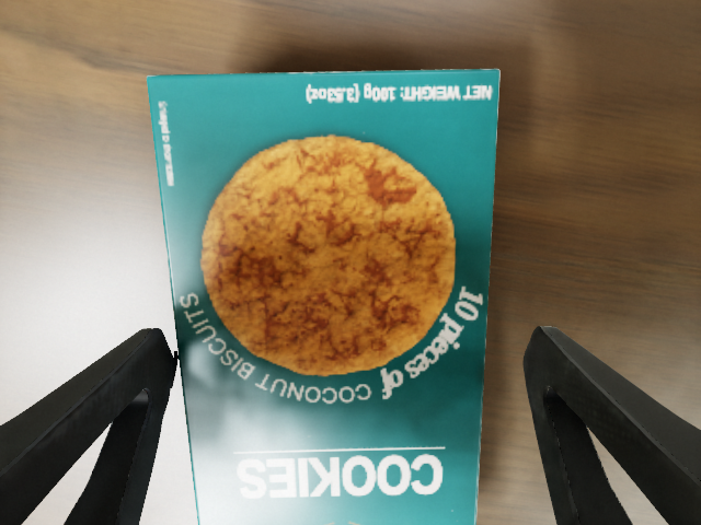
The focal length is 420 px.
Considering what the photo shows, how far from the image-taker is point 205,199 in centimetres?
9.4

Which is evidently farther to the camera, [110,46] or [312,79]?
[110,46]

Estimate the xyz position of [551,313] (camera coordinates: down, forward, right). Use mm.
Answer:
(18, 146, 71)

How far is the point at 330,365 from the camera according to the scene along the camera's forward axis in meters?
0.10

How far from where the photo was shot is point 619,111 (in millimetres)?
132

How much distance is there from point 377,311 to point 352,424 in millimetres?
31

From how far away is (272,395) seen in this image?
4.11 inches

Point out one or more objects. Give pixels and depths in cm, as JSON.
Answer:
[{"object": "teal cookie box", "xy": [355, 343], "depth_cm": 10.2}]

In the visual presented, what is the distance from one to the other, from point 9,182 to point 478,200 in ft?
0.48

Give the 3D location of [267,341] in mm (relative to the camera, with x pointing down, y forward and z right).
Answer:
(19, 101, -20)

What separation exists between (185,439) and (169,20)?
14.2 centimetres

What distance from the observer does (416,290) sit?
0.10 meters

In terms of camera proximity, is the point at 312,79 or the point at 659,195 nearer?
the point at 312,79

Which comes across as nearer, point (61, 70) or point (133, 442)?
point (133, 442)

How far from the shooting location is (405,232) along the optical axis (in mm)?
96

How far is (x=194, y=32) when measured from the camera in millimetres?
126

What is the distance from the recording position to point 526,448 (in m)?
0.16

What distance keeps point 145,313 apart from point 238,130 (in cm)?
8.5
